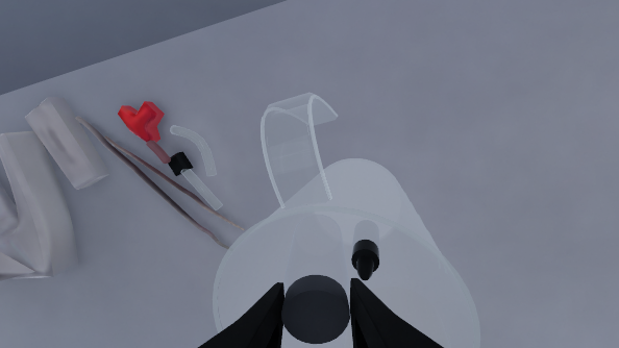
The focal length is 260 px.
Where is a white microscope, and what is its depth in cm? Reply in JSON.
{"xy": [8, 243], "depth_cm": 26.8}
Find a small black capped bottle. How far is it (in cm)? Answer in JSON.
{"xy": [364, 232], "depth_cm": 18.8}
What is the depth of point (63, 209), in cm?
27.3
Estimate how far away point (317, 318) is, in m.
0.095
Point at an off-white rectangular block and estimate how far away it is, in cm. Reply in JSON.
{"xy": [70, 148], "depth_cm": 23.9}
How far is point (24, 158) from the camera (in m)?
0.247
